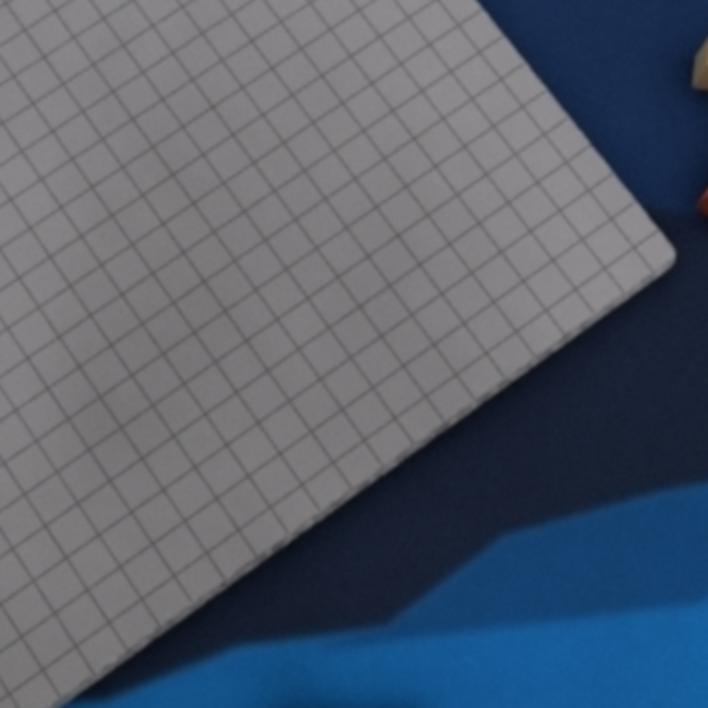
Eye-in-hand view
(1) Estimate, in the real 3D scene, the distance from the spot at x=385, y=636 to the spot at x=699, y=93. [millimetres]
Solution: 140 mm
(2) Estimate how far from the lens the spot at x=699, y=93 is. [millimetres]
Solution: 207 mm
(3) Is the spot at x=385, y=636 less than 300 mm out from the lens? Answer yes or no.
Solution: yes
(4) distance from the spot at x=479, y=448 to the spot at x=292, y=501, in millimetres?
Solution: 41 mm
